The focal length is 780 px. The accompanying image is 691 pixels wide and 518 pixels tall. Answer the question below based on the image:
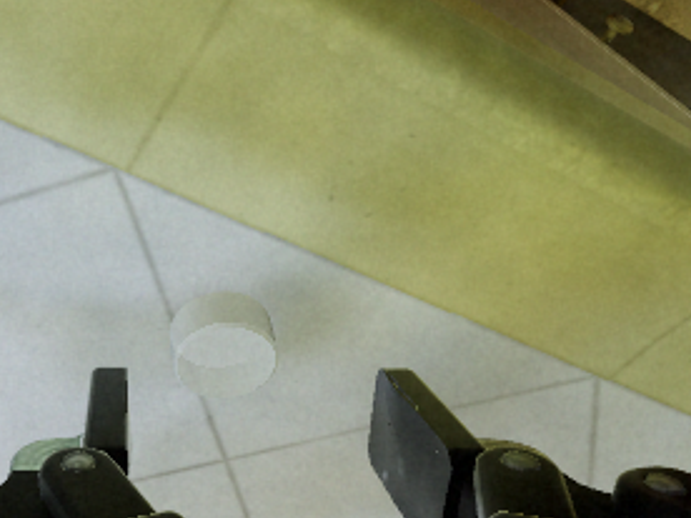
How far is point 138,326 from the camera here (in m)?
0.200

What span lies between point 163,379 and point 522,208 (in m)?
0.100

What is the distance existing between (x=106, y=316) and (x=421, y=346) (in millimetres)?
87

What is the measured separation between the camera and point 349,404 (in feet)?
0.775

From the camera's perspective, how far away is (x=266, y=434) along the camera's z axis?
236mm

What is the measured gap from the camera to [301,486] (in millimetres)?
255

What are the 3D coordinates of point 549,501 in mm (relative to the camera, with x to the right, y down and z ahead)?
(26, 34, 119)

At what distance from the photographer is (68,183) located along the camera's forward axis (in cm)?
17.1

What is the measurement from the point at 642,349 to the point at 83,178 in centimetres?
16.2

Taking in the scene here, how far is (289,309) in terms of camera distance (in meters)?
0.209

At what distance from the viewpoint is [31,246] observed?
17.8 centimetres

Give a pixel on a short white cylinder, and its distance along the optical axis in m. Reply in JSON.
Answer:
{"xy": [211, 359], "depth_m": 0.195}

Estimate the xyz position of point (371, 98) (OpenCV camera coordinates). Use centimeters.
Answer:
(0.4, -3.4, 17.7)

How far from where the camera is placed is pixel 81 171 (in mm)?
170
